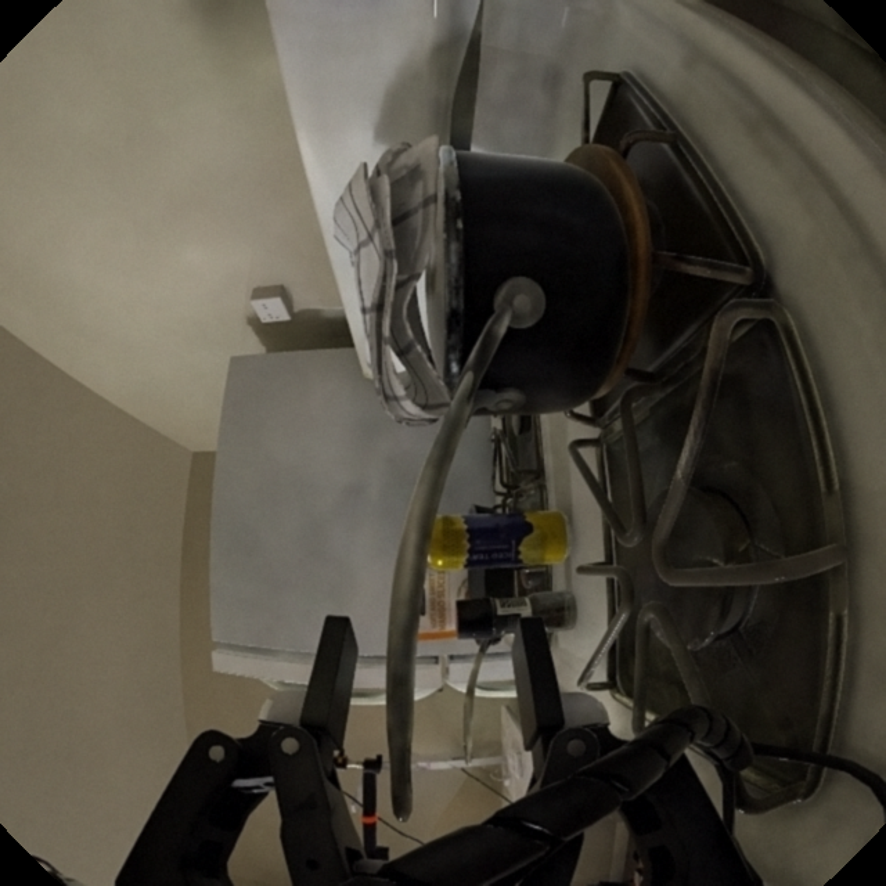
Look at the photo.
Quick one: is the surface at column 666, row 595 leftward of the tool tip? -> No
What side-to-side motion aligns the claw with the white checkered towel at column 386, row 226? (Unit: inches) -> left by 0.8
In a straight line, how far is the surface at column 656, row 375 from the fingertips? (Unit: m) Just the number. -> 0.197
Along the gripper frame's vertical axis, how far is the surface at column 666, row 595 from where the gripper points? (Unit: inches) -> down by 2.5
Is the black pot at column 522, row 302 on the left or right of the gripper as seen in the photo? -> right
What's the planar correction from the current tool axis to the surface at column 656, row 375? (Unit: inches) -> right by 5.3, up by 1.3
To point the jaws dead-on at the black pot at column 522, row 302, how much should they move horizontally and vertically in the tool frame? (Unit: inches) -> right by 1.4, up by 3.2
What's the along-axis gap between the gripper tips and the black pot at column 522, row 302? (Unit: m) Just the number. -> 0.093
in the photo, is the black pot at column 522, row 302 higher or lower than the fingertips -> Higher
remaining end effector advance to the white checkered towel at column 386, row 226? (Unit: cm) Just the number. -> 9.8
